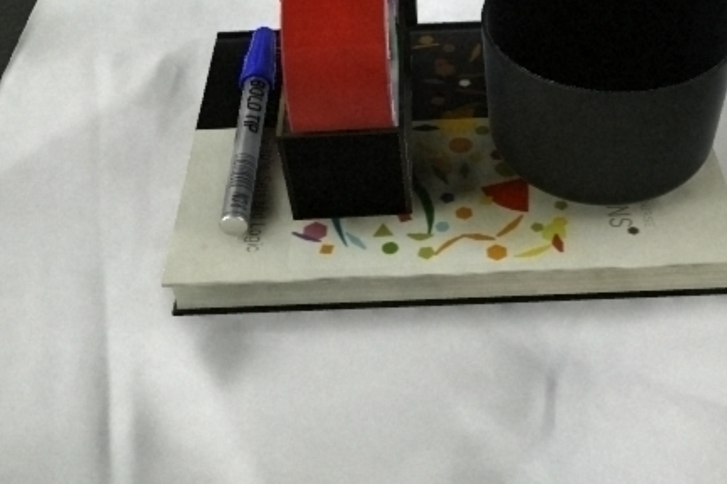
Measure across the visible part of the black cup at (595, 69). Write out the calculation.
Real size ≈ 11.8 cm
Edge pixels: (483, 39), (723, 103)
Size in the image = √((723 − 483)² + (103 − 39)²) = 248 px
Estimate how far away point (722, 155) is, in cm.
60.6
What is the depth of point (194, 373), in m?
0.504
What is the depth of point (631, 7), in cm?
58.6
